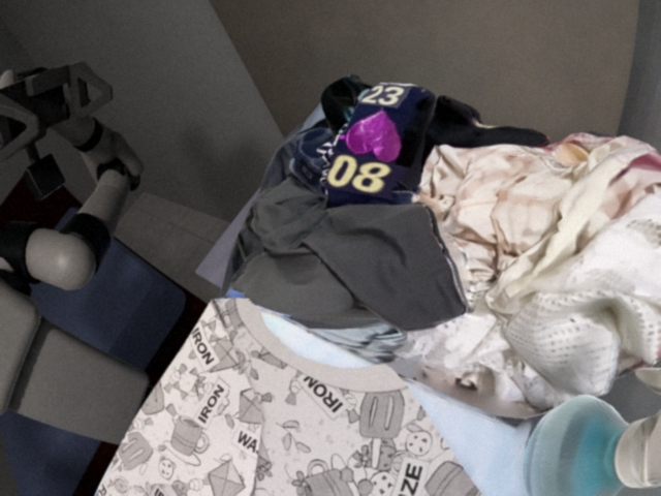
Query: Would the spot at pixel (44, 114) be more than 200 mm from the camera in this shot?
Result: Yes.
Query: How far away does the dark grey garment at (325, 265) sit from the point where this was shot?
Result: Roughly 439 mm.
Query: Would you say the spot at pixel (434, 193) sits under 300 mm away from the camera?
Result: No.
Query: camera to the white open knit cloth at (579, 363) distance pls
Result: Roughly 249 mm.
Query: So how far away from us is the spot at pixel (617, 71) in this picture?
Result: Roughly 356 mm.
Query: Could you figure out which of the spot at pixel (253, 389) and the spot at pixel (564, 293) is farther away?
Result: The spot at pixel (253, 389).
